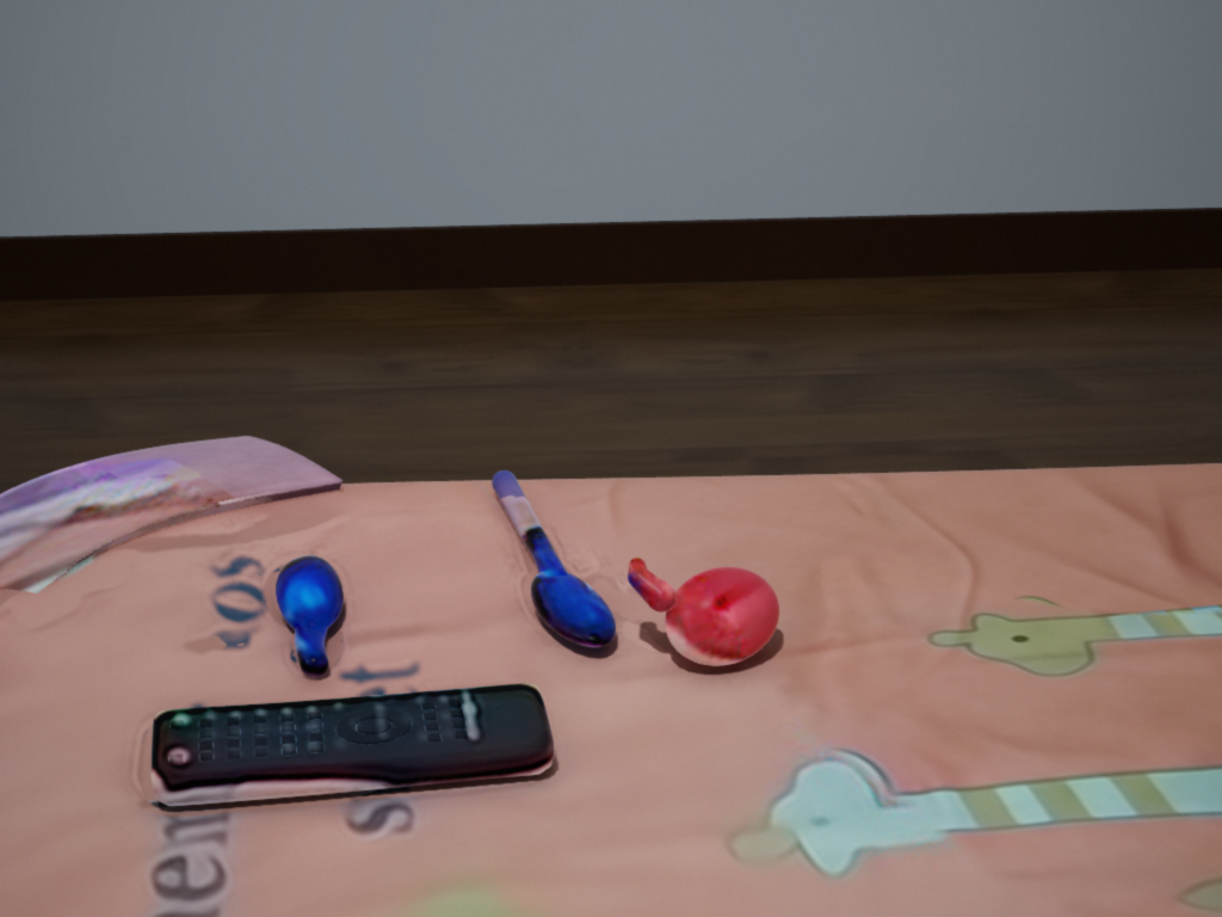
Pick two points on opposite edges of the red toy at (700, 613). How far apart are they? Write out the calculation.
Real size: about 5.9 cm
Opposite edges: (652, 609), (777, 621)
Size in pixels = sqrt((777 - 652)^2 + (621 - 609)^2) = 126 px
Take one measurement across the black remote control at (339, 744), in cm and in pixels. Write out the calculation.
Real size: about 16.7 cm
Opposite edges: (151, 759), (551, 729)
Size in pixels = sqrt((551 - 151)^2 + (759 - 729)^2) = 401 px
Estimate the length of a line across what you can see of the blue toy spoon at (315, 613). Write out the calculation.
Real size: about 2.8 cm
Opposite edges: (288, 624), (343, 604)
Size in pixels = sqrt((343 - 288)^2 + (624 - 604)^2) = 59 px
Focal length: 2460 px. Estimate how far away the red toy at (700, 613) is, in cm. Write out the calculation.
Distance = focal length * real size / size in pixels = 2460 * 5.9 / 126 = 115.2 cm
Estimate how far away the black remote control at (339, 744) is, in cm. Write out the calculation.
Distance = focal length * real size / size in pixels = 2460 * 16.7 / 401 = 102.4 cm
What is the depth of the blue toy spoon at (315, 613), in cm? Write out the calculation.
Distance = focal length * real size / size in pixels = 2460 * 2.8 / 59 = 116.7 cm
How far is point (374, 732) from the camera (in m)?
1.043
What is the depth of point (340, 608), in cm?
115.0
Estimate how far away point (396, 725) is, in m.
1.049
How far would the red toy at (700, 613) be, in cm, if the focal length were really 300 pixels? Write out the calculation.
Distance = focal length * real size / size in pixels = 300 * 5.9 / 126 = 14.0 cm
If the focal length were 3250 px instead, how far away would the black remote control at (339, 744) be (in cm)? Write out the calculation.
Distance = focal length * real size / size in pixels = 3250 * 16.7 / 401 = 135.3 cm
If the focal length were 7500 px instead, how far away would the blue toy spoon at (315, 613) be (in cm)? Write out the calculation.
Distance = focal length * real size / size in pixels = 7500 * 2.8 / 59 = 355.9 cm
